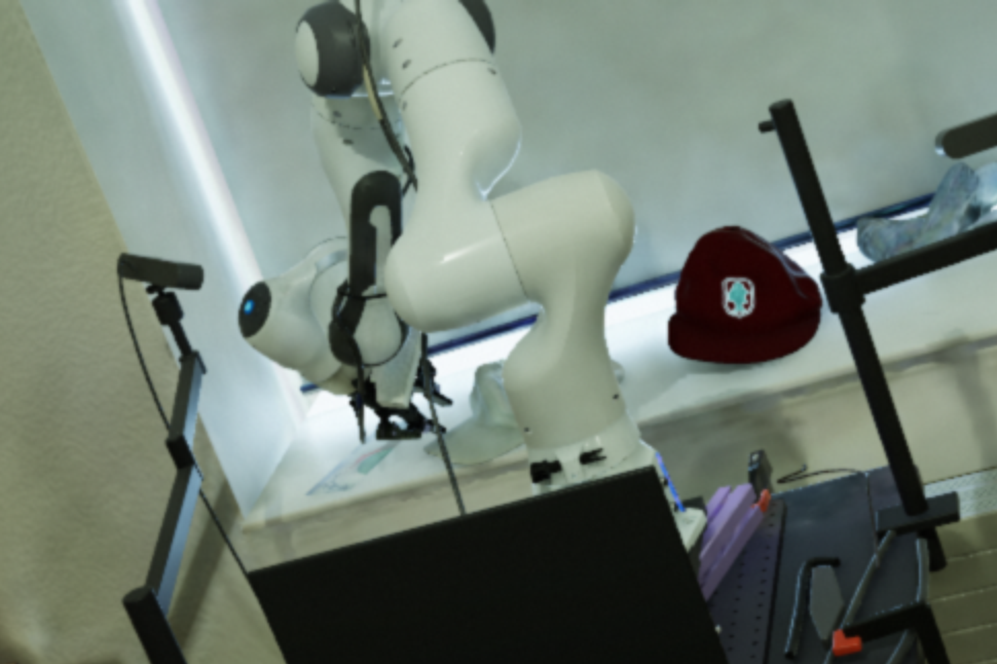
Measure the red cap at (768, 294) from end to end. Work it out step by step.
True span: about 18.4 cm
Endpoints: (674, 294), (822, 294)
Apparent span = 822 - 674 = 148 px
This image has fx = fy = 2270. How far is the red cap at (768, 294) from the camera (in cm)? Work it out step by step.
Depth = focal length * true span / apparent span = 2270 * 18.4 / 148 = 282.2 cm
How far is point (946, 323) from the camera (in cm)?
266.6
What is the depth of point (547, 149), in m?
3.05
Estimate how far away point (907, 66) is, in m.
2.92
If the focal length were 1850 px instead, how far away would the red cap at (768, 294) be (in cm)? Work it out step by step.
Depth = focal length * true span / apparent span = 1850 * 18.4 / 148 = 230.0 cm
